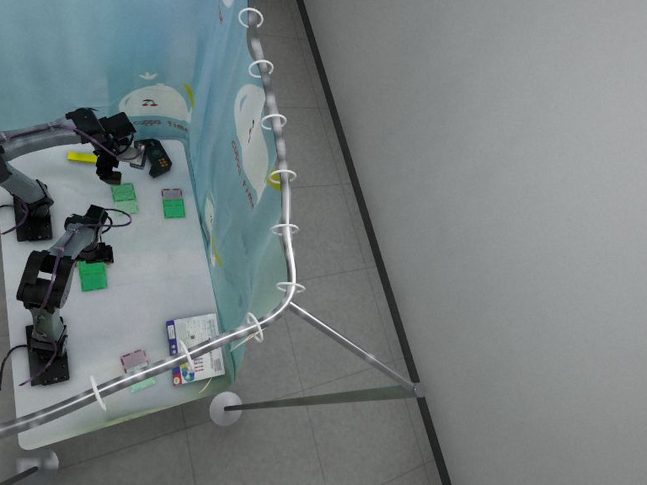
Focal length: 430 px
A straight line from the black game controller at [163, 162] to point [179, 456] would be 1.35 meters long.
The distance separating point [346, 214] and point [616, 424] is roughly 1.86 meters.
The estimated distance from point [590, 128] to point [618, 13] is 0.36 meters.
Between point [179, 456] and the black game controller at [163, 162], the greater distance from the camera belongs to point [179, 456].
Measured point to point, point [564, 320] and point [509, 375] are 0.43 meters apart.
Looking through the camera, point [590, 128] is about 1.42 meters away.
